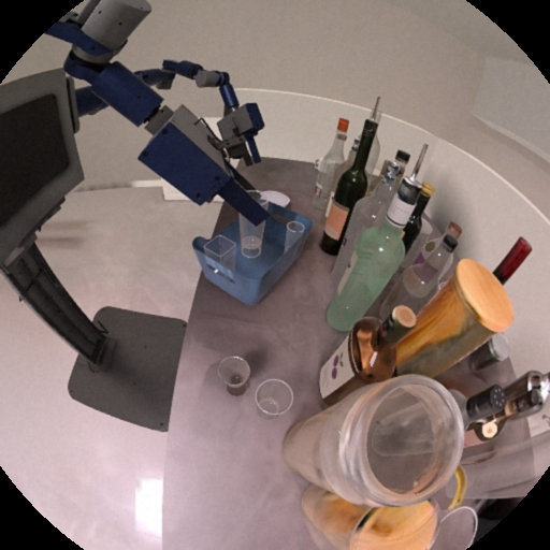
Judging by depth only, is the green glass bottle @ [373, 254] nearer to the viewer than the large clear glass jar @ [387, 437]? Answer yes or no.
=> no
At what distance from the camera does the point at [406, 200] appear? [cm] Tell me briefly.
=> Roughly 24.6 cm.
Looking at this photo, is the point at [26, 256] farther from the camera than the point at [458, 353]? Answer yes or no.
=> yes
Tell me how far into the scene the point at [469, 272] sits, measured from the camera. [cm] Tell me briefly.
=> The depth is 19.7 cm.
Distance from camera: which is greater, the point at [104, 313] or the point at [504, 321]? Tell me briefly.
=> It would be the point at [104, 313].
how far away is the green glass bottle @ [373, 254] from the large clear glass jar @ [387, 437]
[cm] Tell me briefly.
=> Close to 24.0 cm.
